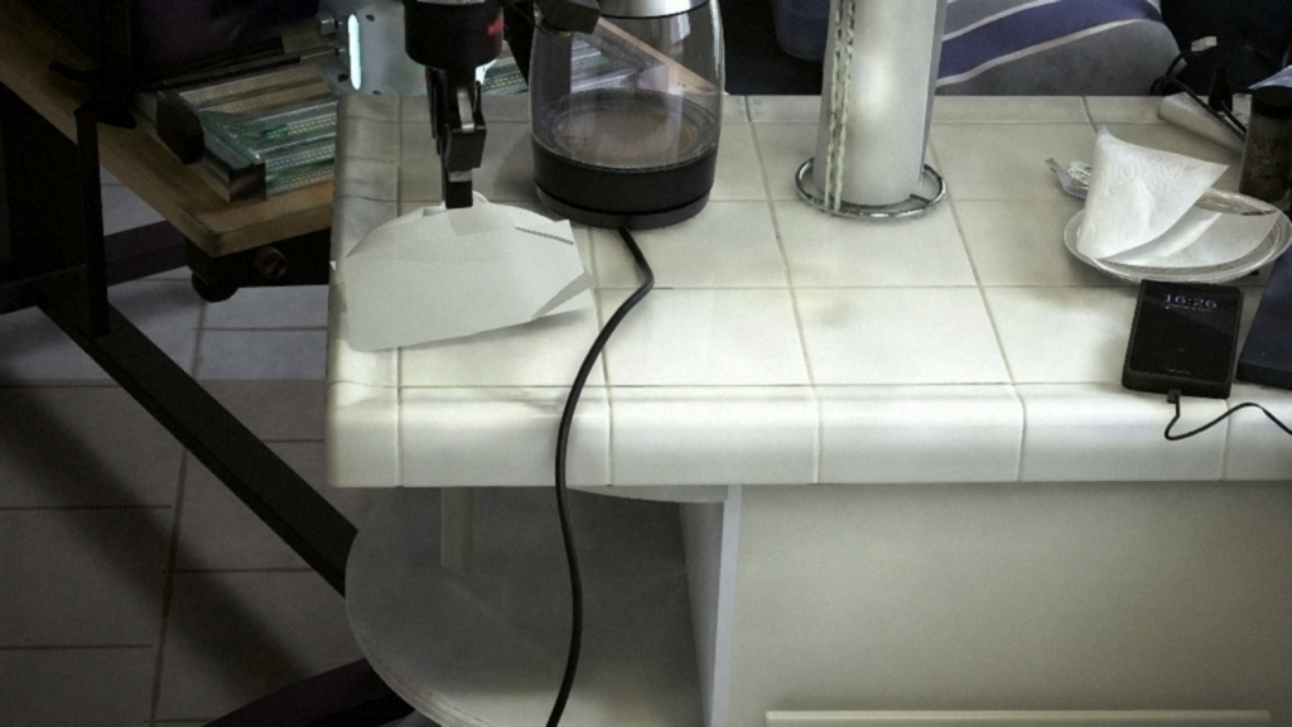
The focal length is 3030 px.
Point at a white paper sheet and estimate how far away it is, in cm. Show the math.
Location: (499, 284)
Edges: (345, 291), (574, 240)
Size in pixels = sqrt((574 - 345)**2 + (291 - 240)**2) = 235 px
Actual size ~ 17.9 cm
Depth = focal length * actual size / size in pixels = 3030 * 17.9 / 235 = 230.8 cm
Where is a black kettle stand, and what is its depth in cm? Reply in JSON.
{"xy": [606, 224], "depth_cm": 246.4}
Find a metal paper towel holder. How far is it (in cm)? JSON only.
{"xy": [844, 102], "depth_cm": 245.4}
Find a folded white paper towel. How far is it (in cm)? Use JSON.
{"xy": [1123, 211], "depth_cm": 243.6}
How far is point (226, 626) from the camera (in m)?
3.592
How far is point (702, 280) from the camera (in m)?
2.401
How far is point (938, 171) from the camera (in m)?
2.593
